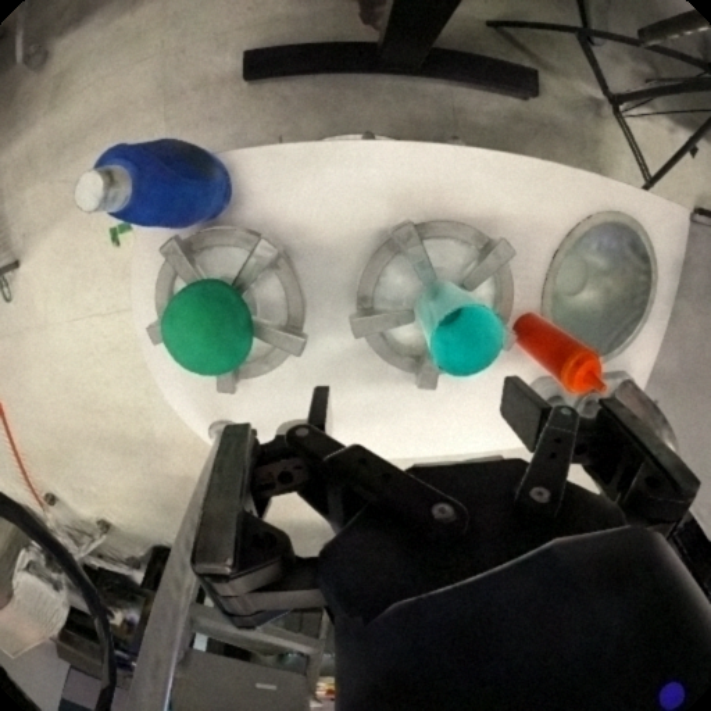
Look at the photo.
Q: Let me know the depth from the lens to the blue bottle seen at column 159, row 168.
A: 0.131 meters
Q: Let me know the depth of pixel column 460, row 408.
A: 0.318 meters
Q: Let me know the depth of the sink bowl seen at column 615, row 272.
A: 0.293 meters
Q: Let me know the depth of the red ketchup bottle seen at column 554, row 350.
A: 0.215 meters
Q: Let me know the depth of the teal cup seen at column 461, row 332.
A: 0.240 meters
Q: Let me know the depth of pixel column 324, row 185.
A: 0.220 meters
